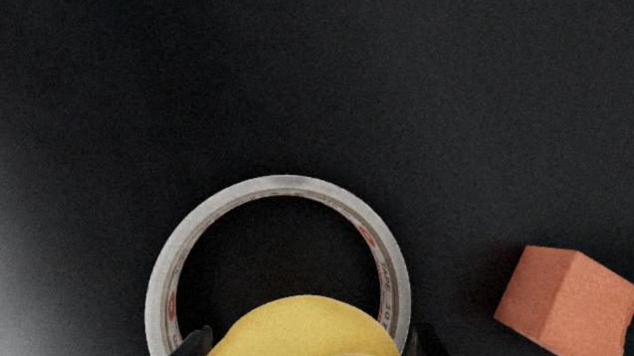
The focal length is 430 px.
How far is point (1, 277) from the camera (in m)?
0.146
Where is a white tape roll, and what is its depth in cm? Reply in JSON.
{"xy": [161, 338], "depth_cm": 13.8}
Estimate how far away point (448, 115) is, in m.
0.185
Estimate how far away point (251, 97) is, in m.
0.168
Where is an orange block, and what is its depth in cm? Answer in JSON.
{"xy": [553, 289], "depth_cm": 15.5}
